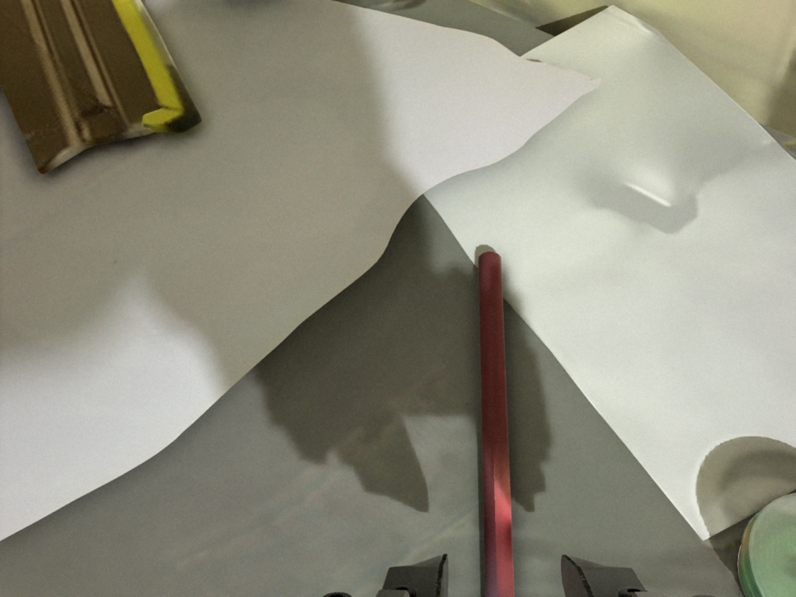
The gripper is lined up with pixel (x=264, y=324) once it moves 7.9 cm left and 6.8 cm up.
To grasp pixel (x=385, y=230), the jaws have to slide left.
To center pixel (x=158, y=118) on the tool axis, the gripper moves 14.3 cm left and 15.6 cm up.
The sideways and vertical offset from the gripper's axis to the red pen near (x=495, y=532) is 0.2 cm left and 0.4 cm up.
